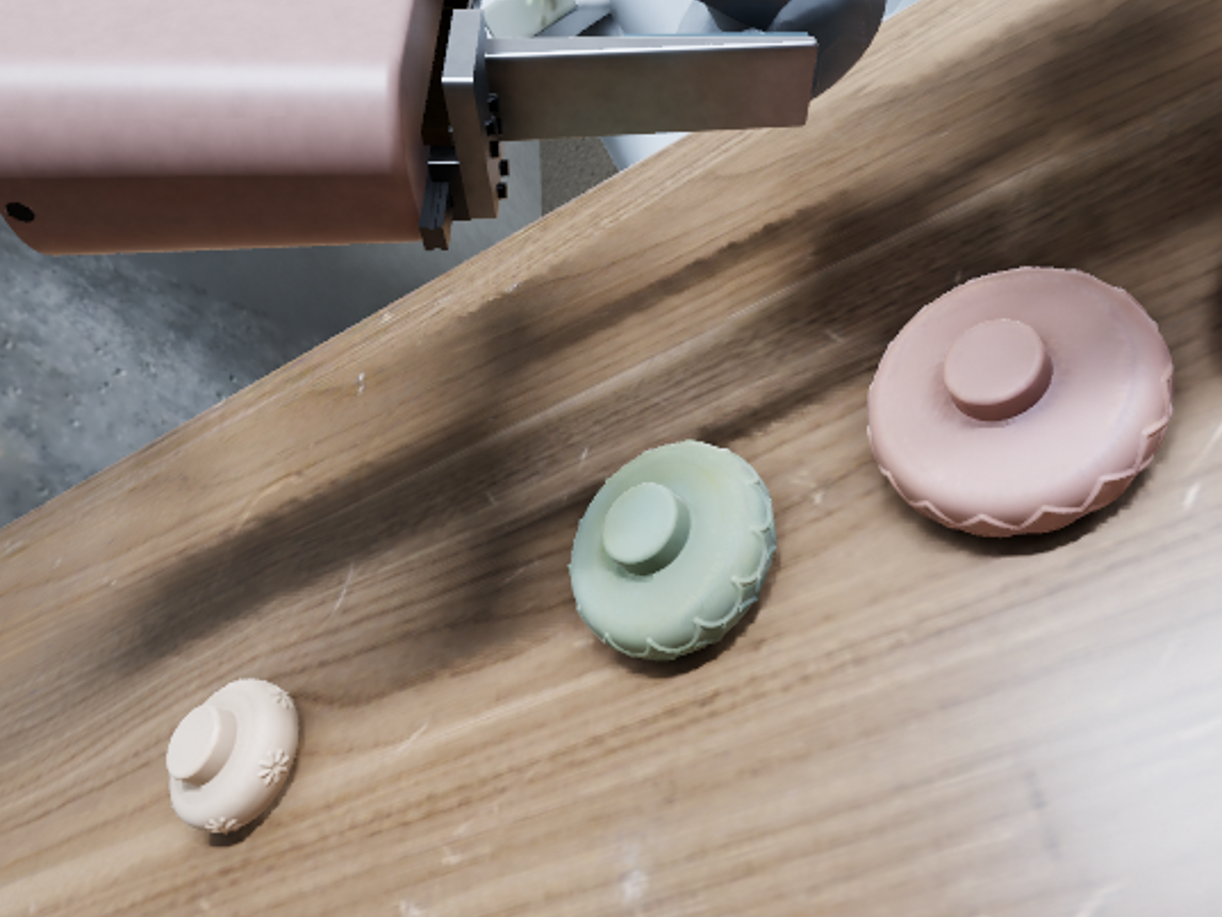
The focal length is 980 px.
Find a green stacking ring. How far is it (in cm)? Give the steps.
Pixel: (681, 585)
Endpoints: (591, 631), (753, 469)
Apparent span = √((753 − 591)² + (631 − 469)²) = 229 px
Actual span ≈ 6.4 cm
Depth = focal length × actual span ÷ apparent span = 980 × 6.4 ÷ 229 = 27.4 cm
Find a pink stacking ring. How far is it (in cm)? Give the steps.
Pixel: (963, 406)
Endpoints: (881, 471), (1160, 332)
Apparent span = √((1160 − 881)² + (471 − 332)²) = 312 px
Actual span ≈ 7.3 cm
Depth = focal length × actual span ÷ apparent span = 980 × 7.3 ÷ 312 = 22.9 cm
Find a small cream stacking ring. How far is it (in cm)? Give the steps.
Pixel: (212, 742)
Endpoints: (232, 682), (232, 830)
Apparent span = 830 − 682 = 148 px
Actual span ≈ 5.0 cm
Depth = focal length × actual span ÷ apparent span = 980 × 5.0 ÷ 148 = 33.1 cm
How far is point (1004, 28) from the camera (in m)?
0.331
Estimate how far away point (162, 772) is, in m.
0.369
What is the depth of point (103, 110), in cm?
18.8
